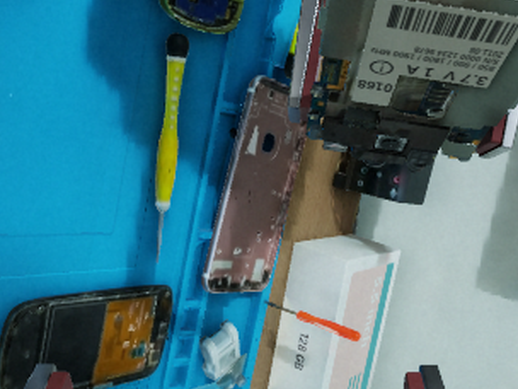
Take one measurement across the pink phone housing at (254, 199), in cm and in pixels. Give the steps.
True size ≈ 14.0 cm
Edge pixels: (232, 291), (284, 83)
Apparent size = √((284 − 232)² + (291 − 83)²) = 214 px
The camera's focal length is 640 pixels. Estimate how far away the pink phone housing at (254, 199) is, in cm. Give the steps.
Distance from the camera = focal length × true size ÷ apparent size = 640 × 14.0 ÷ 214 = 41.9 cm
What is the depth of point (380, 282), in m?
0.52
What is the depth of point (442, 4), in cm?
13.9
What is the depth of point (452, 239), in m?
0.55
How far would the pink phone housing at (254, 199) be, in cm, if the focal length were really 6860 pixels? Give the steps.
Distance from the camera = focal length × true size ÷ apparent size = 6860 × 14.0 ÷ 214 = 448.8 cm
